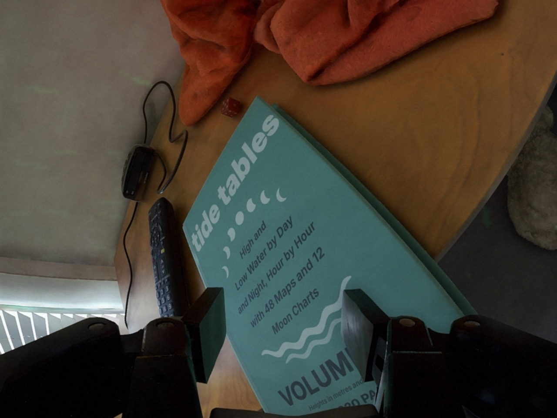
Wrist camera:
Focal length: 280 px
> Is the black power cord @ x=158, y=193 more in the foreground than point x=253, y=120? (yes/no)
no
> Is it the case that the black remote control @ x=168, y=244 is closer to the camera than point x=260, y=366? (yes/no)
no
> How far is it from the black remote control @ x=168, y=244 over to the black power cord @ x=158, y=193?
about 70 mm
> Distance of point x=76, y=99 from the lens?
about 379 mm
